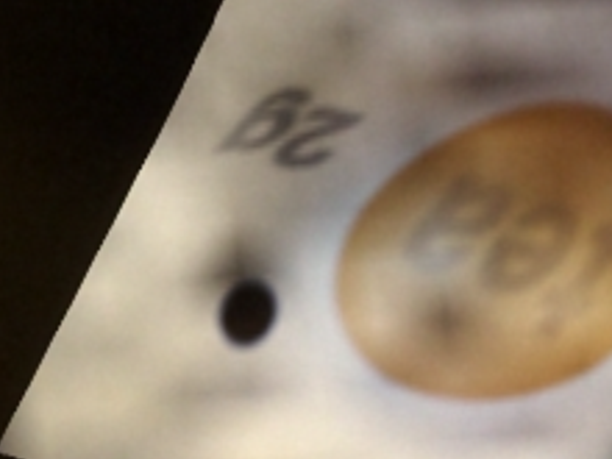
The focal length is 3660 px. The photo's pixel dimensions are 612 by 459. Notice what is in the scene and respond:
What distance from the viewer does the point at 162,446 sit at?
429 millimetres

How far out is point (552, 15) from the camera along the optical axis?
457mm

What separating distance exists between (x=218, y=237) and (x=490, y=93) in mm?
39

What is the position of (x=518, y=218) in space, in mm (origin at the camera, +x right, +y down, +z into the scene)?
(26, -1, 445)

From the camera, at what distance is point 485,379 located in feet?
1.422

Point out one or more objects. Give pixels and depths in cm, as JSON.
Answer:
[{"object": "small white packet", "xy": [407, 212], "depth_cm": 44.5}]

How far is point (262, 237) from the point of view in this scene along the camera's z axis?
1.450 ft

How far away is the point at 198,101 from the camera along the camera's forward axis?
45.3 centimetres

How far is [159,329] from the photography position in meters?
0.436

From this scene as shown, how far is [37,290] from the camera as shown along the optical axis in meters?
0.441

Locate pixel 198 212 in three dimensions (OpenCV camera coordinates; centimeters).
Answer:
(-1.3, -0.2, 44.4)

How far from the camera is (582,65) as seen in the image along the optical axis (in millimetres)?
454
